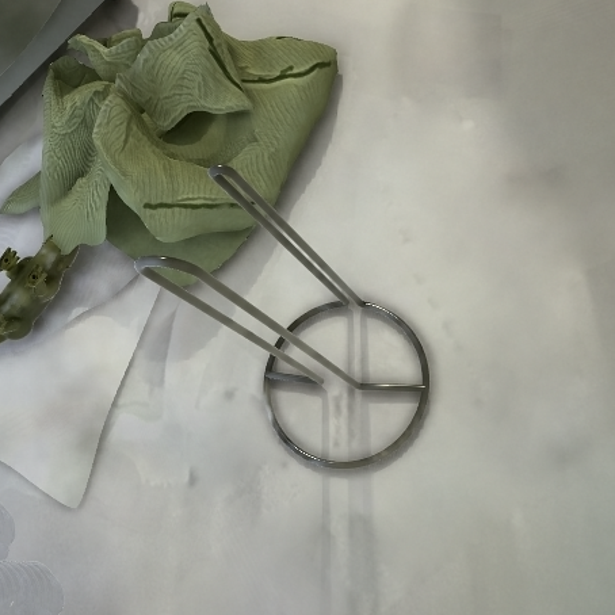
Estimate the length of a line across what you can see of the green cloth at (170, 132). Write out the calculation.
Real size ~ 21.2 cm
Edge pixels: (127, 254), (212, 16)
Size in the image = sqrt((212 - 127)**2 + (254 - 16)**2) = 253 px
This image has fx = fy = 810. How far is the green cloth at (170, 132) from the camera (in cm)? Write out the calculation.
Depth = focal length * real size / size in the image = 810 * 21.2 / 253 = 67.9 cm
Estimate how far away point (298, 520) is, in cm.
58.8
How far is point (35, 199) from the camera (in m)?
0.78
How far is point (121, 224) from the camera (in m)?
0.73
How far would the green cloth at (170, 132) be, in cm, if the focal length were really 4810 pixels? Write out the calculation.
Depth = focal length * real size / size in the image = 4810 * 21.2 / 253 = 403.1 cm
